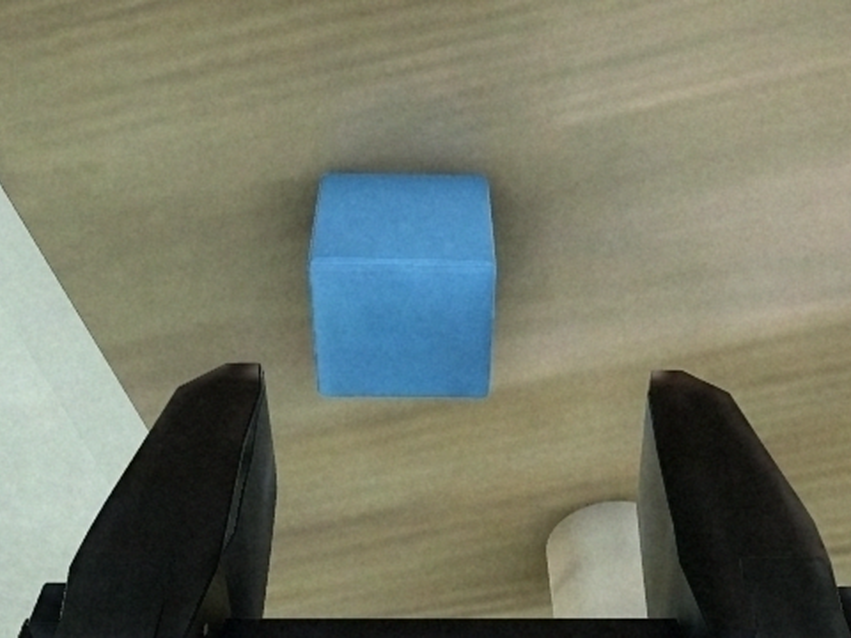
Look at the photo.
How far should the hand move laterally to line up with the blue cube? (Unit: inches)
Answer: left by 0.3
Verify: TCP axis passes within 2in of the point at <369, 94>.
Answer: yes
Along the line the hand is pointing, how far ahead of the fingertips does the blue cube lie? (Unit: inches) Just the number.
Answer: 0.9
How far must the fingertips go to be at the point at <213, 316>? (Unit: inches) Just the number.
Answer: 2.8
How much more forward travel do the fingers need to be level with the point at <369, 94>? (Unit: inches) Just the number.
Answer: 2.0
